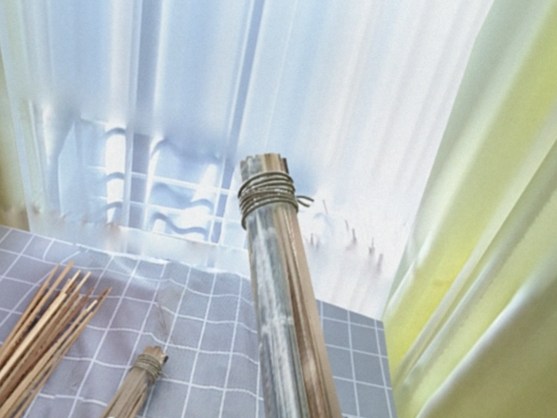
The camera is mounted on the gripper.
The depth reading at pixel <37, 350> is 44.8 cm.
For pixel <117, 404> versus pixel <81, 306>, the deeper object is pixel <81, 306>.
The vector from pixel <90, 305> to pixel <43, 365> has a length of 10.2 cm.
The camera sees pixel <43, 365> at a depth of 43.9 cm.
